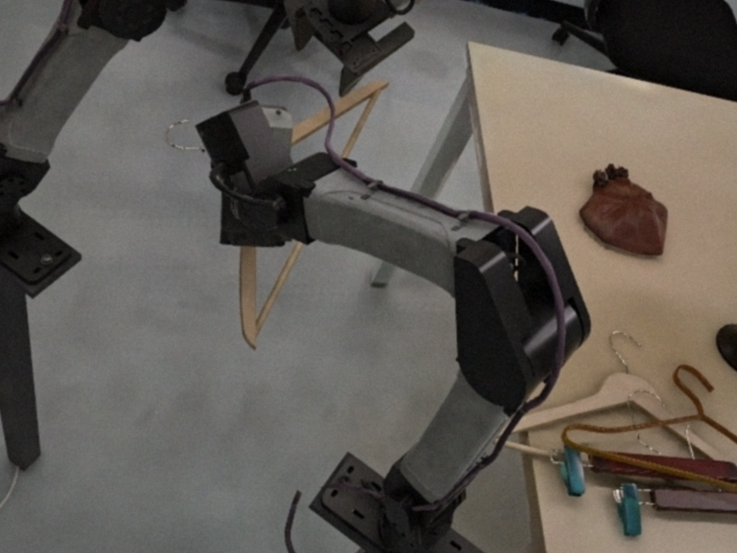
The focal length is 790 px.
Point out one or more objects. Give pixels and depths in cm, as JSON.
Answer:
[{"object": "pale wooden hanger", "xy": [248, 307], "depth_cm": 92.3}, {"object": "brown hanger", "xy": [628, 460], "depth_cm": 100.6}, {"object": "brown leather pouch", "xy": [616, 201], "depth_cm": 131.0}, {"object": "swivel chair", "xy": [696, 34], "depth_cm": 242.8}]

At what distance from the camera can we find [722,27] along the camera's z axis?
2502mm

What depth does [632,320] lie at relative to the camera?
3.956ft

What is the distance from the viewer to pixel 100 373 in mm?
1700

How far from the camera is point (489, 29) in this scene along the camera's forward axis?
9.421 ft

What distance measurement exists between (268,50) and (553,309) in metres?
2.04

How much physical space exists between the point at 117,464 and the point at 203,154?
2.927 ft

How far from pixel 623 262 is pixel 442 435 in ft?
2.21

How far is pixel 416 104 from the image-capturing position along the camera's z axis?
2.51 m

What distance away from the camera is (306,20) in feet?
3.27

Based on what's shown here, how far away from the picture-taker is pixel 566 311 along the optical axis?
61.2 centimetres

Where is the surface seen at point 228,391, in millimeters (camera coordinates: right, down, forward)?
(-310, 256, 1761)

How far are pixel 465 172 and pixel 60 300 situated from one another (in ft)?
4.01

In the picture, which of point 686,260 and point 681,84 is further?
point 681,84

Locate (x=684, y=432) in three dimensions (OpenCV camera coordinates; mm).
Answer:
(433, 213, 1094)

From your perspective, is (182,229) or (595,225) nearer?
(595,225)

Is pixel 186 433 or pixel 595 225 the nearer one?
pixel 595 225

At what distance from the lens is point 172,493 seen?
1.60 meters
